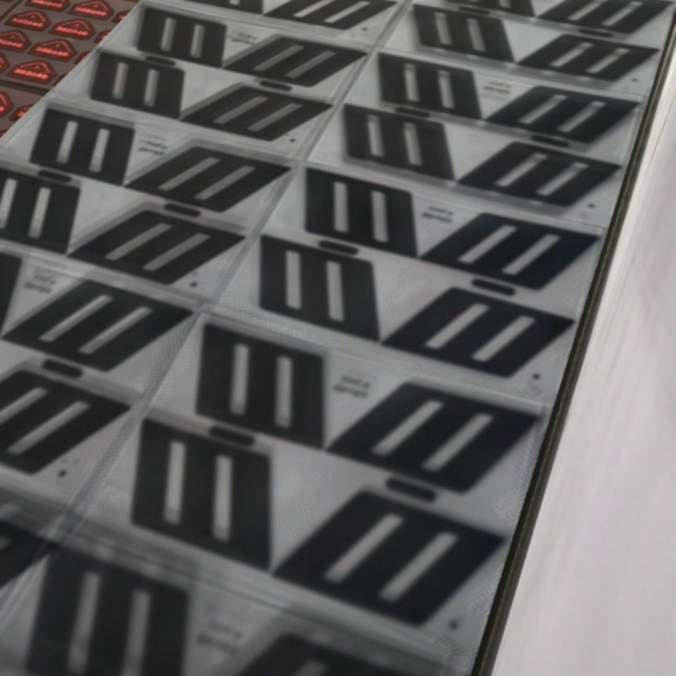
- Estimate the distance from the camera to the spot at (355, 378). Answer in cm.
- 40.8 centimetres
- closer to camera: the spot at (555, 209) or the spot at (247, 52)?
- the spot at (555, 209)
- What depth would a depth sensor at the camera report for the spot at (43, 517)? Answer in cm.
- 36.7 centimetres
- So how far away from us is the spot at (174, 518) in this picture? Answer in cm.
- 36.5 centimetres
